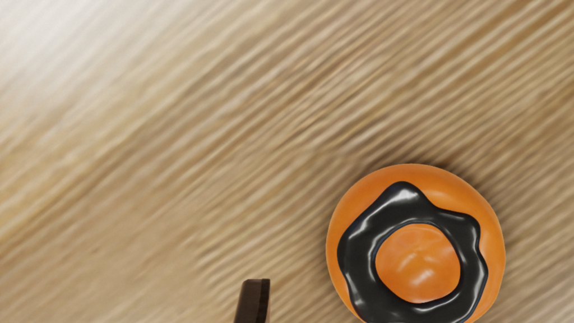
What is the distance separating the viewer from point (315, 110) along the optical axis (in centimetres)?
23.1

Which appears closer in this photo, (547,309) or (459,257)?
(459,257)

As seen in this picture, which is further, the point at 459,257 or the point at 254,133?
the point at 254,133

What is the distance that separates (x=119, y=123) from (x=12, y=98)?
3.9 centimetres

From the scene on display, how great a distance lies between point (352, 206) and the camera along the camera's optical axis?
0.216 metres

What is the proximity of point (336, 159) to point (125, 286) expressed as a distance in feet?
0.309

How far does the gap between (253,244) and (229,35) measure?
0.251 ft

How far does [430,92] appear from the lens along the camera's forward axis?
0.226 meters

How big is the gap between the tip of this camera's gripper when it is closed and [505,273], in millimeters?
87

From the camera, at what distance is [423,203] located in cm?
20.9

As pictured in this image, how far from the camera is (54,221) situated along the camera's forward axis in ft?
0.812

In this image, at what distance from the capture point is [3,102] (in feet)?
0.777

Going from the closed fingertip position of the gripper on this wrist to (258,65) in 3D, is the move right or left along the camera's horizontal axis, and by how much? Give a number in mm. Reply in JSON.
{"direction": "left", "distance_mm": 50}

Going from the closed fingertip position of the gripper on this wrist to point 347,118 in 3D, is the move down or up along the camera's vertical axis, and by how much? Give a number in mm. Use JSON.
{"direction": "up", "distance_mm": 48}

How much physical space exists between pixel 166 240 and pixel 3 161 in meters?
0.066

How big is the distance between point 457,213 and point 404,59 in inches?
2.15

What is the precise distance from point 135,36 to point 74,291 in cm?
10.1

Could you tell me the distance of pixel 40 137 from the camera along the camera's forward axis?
239 mm

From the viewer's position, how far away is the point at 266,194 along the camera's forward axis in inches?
9.43

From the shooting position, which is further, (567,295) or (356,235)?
(567,295)

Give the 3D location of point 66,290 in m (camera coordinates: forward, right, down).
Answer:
(0.255, -0.084, 0.049)

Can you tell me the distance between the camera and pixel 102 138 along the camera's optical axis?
23.8 centimetres

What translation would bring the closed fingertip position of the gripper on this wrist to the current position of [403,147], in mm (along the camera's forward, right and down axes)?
(68, 0, -38)

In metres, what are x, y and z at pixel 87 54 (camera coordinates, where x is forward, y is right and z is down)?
(0.231, -0.069, -0.037)

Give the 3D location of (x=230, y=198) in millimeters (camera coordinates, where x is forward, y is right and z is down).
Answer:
(241, -20, 14)
